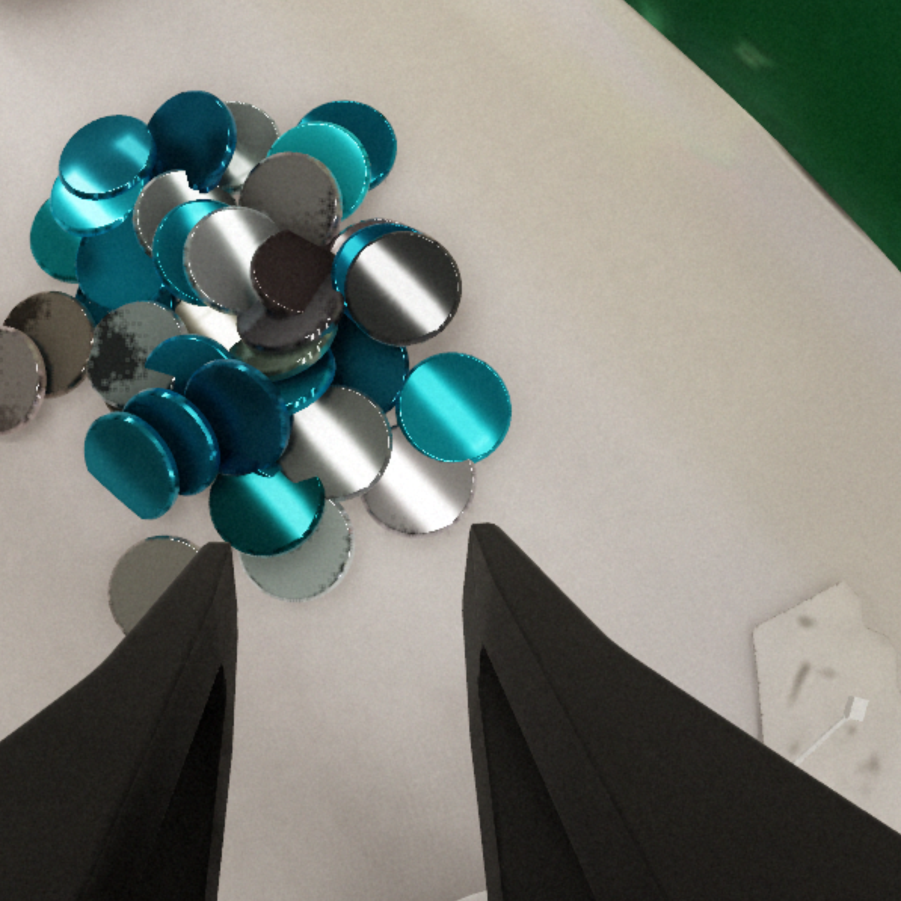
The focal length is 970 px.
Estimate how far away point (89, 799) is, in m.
0.06
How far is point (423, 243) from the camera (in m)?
0.23
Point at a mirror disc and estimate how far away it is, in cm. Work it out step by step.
Position in the image: (447, 426)
Edges: (404, 384), (507, 432)
Span in the image = √((507 − 404)² + (432 − 384)²) = 114 px
Physical span ≈ 2.7 cm
Depth = focal length × physical span ÷ span in the image = 970 × 2.7 ÷ 114 = 23.0 cm
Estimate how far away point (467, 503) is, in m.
0.22
